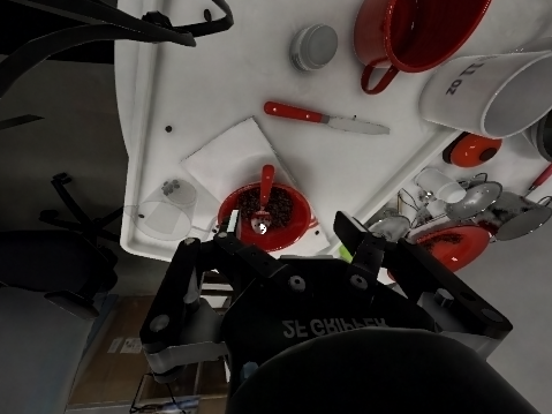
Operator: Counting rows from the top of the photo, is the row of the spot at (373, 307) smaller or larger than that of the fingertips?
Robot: Larger
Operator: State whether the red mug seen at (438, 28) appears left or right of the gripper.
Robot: Right
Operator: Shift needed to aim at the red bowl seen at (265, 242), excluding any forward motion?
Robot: Left by 1.4 cm, down by 14.3 cm
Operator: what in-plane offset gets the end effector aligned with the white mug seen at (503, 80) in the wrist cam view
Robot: Right by 22.1 cm, up by 12.1 cm
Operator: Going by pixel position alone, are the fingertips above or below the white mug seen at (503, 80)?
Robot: Below
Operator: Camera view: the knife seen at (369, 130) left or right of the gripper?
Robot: Right
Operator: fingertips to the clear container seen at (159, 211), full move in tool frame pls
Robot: Left by 20.2 cm, down by 6.1 cm, forward by 14.2 cm
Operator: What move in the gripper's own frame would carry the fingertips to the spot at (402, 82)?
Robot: Right by 18.3 cm, up by 13.6 cm, forward by 13.8 cm
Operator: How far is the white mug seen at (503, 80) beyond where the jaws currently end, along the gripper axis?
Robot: About 4.6 cm
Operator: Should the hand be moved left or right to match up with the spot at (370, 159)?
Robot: Right
